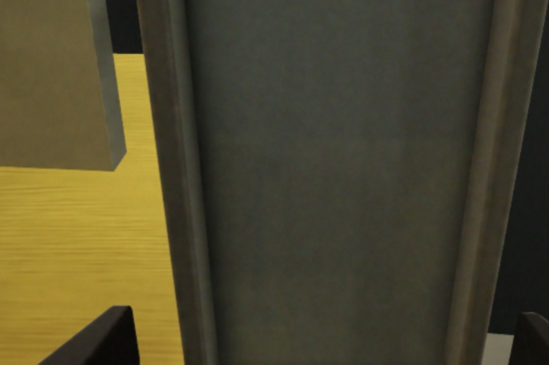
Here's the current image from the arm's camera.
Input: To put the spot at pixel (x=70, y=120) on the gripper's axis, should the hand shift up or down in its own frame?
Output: To aim directly at the spot at pixel (x=70, y=120), the end effector must shift, in its own frame, down.
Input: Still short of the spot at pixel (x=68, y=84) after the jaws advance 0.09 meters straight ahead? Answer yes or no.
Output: yes
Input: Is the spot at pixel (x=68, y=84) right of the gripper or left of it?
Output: Left!
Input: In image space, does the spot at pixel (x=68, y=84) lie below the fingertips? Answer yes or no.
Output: No.
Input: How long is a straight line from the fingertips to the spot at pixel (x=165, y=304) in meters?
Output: About 0.307 meters from the spot at pixel (x=165, y=304).
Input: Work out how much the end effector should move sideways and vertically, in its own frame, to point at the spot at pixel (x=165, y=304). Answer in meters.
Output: Go 0.095 meters to the left and 0.195 meters down.
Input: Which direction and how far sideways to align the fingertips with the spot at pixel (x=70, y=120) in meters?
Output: Should be 0.099 meters to the left.
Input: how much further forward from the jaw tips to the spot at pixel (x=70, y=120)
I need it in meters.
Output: I'd say 0.147 meters.
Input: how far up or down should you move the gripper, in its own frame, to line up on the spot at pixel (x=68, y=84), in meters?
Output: The gripper's vertical error to the spot at pixel (x=68, y=84), expressed in its own frame, is 0.021 meters down.
